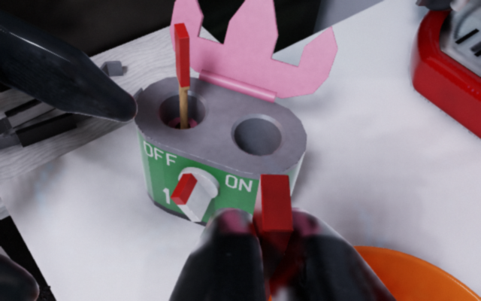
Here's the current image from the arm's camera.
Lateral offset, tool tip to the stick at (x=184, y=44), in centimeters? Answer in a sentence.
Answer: The lateral shift required before the jaws line up with the stick at (x=184, y=44) is 2.8 cm left.
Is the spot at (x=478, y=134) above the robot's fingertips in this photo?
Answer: Yes.
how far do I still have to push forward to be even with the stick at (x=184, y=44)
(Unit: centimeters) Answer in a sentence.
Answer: The fingertips would draw level with the stick at (x=184, y=44) after a forward move of 14.5 cm.
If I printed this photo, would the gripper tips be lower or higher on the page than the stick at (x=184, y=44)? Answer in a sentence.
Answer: In the photo, the gripper tips appear lower than the stick at (x=184, y=44).
